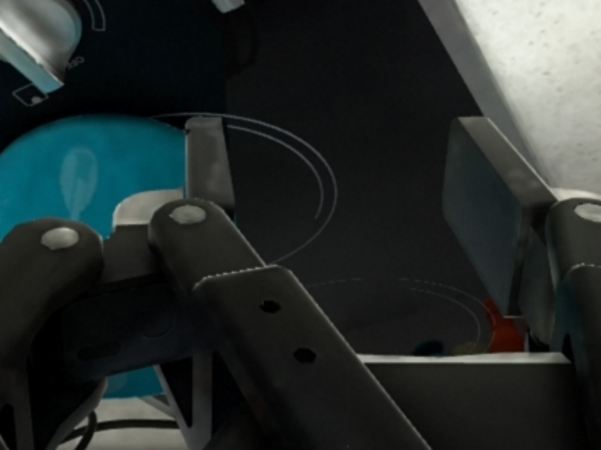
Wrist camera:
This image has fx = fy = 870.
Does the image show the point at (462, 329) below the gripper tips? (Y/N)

Y

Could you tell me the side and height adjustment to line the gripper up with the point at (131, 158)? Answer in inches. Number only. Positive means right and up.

[-1.9, -2.7]

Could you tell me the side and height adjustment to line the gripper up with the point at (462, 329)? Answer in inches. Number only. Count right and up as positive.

[+5.6, -9.8]

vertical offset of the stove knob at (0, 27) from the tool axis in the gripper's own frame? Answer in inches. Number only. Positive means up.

-0.4

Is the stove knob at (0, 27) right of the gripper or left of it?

left

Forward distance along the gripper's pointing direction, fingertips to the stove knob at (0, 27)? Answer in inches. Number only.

4.9

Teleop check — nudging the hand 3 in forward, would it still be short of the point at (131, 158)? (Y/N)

Y

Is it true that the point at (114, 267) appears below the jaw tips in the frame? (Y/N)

Y

